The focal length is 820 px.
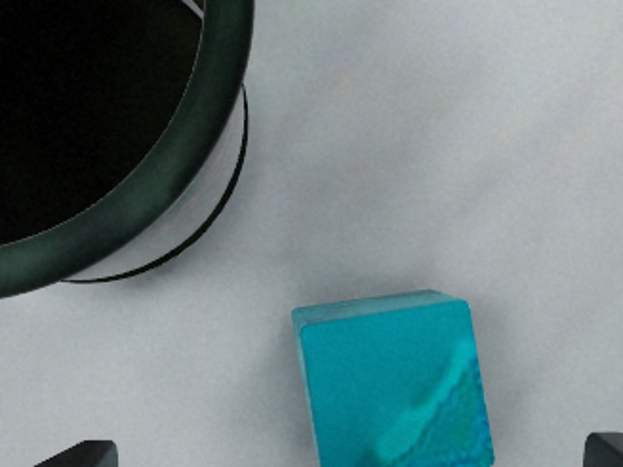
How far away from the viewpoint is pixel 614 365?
0.221 m

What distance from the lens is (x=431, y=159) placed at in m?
0.222

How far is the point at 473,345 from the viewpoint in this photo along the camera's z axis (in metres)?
0.180

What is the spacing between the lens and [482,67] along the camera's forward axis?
225 millimetres

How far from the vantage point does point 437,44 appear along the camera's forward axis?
0.224 m

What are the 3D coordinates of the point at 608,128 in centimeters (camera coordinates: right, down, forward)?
(8.1, -2.9, 22.5)

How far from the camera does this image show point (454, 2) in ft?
0.740

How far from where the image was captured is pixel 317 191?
220 millimetres

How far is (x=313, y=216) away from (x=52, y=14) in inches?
3.38

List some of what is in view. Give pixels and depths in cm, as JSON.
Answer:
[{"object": "teal cube", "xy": [372, 382], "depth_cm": 17.8}]

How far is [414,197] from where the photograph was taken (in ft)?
0.726

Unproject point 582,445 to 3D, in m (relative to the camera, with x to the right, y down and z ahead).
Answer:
(0.073, 0.057, 0.219)
